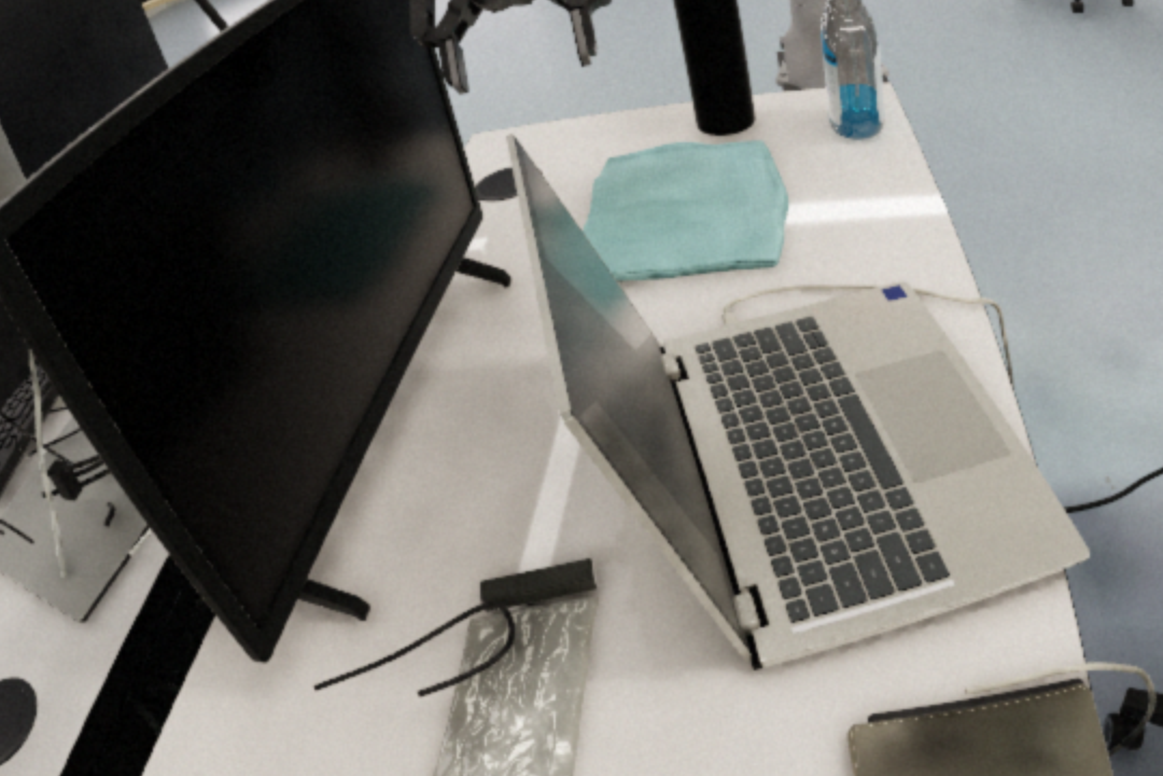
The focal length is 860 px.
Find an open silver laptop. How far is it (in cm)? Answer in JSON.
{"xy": [761, 458], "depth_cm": 58.5}
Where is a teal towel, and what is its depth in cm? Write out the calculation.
Position in the image: (711, 220)
Opposite edges: (588, 213), (788, 207)
Size in pixels = sqrt((788 - 588)^2 + (213 - 207)^2) = 200 px
Actual size ≈ 21.5 cm
Distance = focal length * actual size / size in pixels = 860 * 21.5 / 200 = 92.5 cm
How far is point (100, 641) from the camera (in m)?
0.61
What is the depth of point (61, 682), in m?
0.59
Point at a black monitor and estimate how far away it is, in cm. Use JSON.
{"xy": [259, 358], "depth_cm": 53.5}
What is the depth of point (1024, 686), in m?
0.41
